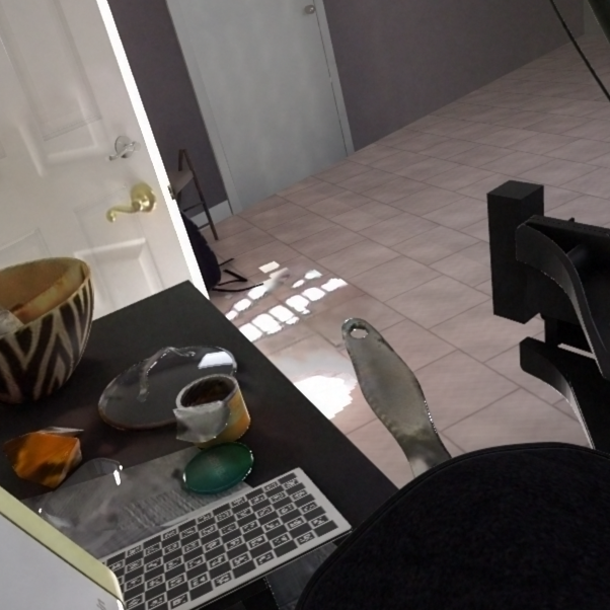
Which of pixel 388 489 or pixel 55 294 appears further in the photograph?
pixel 55 294

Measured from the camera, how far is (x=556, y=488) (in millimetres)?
247

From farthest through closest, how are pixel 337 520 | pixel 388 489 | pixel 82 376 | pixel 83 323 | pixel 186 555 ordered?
pixel 82 376 → pixel 83 323 → pixel 388 489 → pixel 186 555 → pixel 337 520

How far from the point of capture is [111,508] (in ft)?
2.65

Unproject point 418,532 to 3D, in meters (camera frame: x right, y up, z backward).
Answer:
(0.043, -0.085, -0.248)

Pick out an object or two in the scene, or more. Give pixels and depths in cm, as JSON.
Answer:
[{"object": "small container", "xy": [224, 412], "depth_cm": 81.7}, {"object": "orange packet", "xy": [28, 457], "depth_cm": 83.8}, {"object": "green round lid", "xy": [213, 474], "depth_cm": 81.3}]

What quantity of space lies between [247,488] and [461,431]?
1.23 metres

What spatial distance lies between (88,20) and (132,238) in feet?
1.99

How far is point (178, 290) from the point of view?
1.34 metres

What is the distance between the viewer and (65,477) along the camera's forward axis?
88.9 cm

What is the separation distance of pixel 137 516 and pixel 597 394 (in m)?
0.60

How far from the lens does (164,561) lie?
2.184 feet

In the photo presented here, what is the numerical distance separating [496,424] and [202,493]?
1.28 metres

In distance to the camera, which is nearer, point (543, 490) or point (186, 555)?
point (543, 490)

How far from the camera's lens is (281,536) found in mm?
624

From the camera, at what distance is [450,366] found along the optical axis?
2168 mm

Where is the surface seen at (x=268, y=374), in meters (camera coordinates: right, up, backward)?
(-0.054, -0.103, -0.989)

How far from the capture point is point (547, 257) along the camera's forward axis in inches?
13.66
